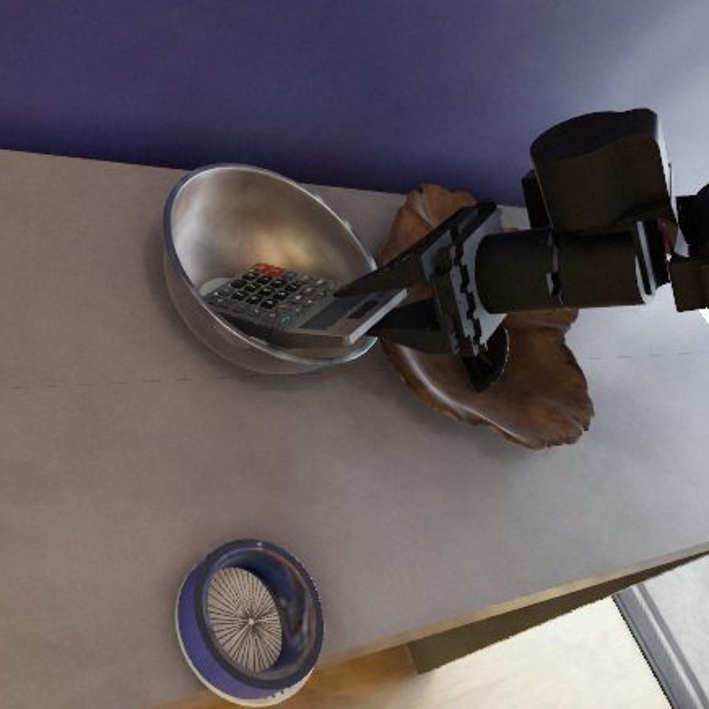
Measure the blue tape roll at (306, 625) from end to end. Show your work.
Actual size ≈ 9.4 cm
Edges: (216, 549), (285, 689)
Size in pixels = √((285 − 216)² + (689 − 549)²) = 156 px
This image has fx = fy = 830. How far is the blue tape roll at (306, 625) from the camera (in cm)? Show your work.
Depth = focal length × actual size / size in pixels = 830 × 9.4 / 156 = 50.0 cm
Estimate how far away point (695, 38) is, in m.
0.908
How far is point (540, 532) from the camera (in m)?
0.732
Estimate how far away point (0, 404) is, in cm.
54.9
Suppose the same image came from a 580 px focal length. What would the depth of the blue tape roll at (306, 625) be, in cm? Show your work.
Depth = focal length × actual size / size in pixels = 580 × 9.4 / 156 = 34.9 cm
